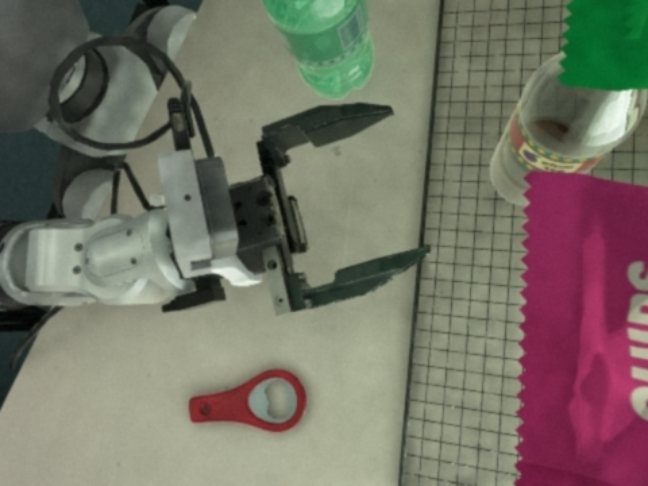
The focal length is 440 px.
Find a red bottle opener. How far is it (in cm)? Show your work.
Location: (253, 392)
Edge pixels: (189, 400), (306, 400)
Apparent size = 306 - 189 = 117 px
Physical size ≈ 9.6 cm
Distance = focal length × physical size / apparent size = 440 × 9.6 / 117 = 36.1 cm
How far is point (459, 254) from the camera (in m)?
0.328
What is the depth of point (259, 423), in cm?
33.7
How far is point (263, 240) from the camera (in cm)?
23.2
